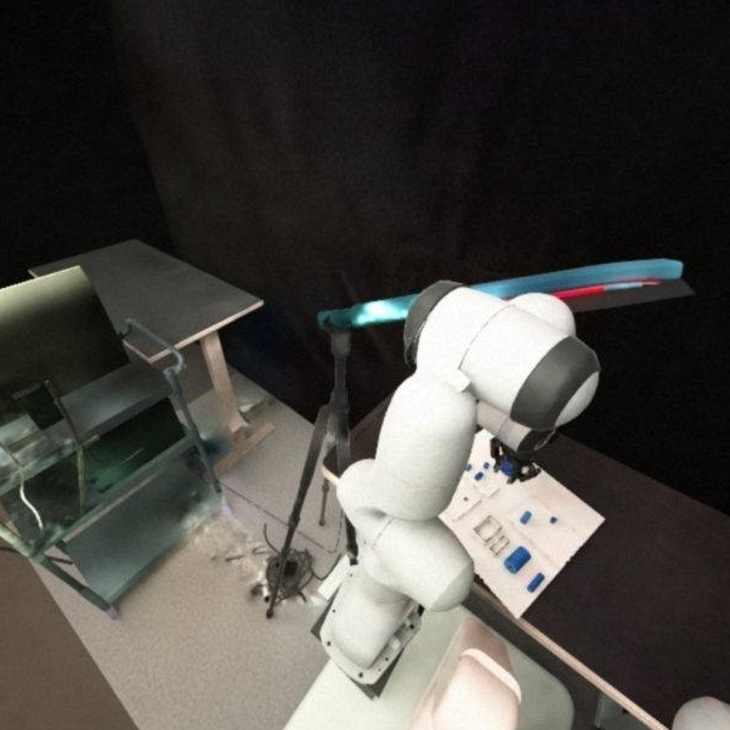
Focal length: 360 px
1. How far back from the lens is the point at column 401, row 433 in m? Digits only.
0.38
2. Is the point at column 28, row 537 or the point at column 572, row 672 the nearer one?
point at column 28, row 537
3. Calculate the distance from the point at column 227, row 564 to the point at column 401, row 433. Report lengths in m. Digits only.
1.78
4. How far away does the point at column 227, row 564 sit from the point where this was shot in m? Digits only.
1.72
5. Where along the depth axis is the point at column 554, row 638, counting from the camera in m? Digits only.
0.74
6. How far does the point at column 198, row 278 sit from the point at column 554, row 638 in m? Digits only.
1.99
